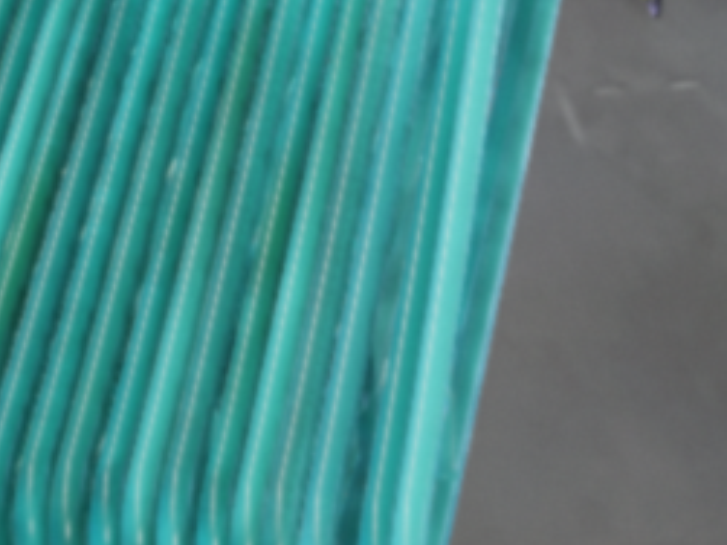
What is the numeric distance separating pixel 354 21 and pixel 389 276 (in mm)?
89

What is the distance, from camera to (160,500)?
42.2 cm

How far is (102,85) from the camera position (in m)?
0.486

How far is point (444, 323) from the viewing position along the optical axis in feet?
1.435

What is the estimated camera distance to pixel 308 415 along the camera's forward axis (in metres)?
0.427

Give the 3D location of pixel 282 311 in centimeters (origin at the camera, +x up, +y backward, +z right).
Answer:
(-1.0, -44.3, -2.0)

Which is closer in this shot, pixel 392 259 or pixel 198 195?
pixel 198 195

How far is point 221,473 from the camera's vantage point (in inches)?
16.60

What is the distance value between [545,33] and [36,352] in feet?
0.921

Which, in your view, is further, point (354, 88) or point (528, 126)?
point (528, 126)

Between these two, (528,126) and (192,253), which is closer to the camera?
(192,253)

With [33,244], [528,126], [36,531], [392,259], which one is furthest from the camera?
[528,126]

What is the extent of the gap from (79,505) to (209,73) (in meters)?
0.126

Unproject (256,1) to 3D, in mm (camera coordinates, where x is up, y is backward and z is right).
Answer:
(74, -495, -29)

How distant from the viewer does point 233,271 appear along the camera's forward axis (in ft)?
1.479

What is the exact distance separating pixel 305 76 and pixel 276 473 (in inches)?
4.60

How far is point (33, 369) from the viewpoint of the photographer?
17.46 inches

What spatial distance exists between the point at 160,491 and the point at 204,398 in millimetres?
25

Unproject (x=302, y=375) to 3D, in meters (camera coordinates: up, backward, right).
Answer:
(-0.025, -0.432, -0.015)

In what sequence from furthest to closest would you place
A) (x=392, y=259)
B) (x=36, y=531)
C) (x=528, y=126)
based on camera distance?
(x=528, y=126), (x=392, y=259), (x=36, y=531)

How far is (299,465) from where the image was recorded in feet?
1.381

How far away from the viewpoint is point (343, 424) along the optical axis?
425 millimetres

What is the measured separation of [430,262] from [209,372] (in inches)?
2.43
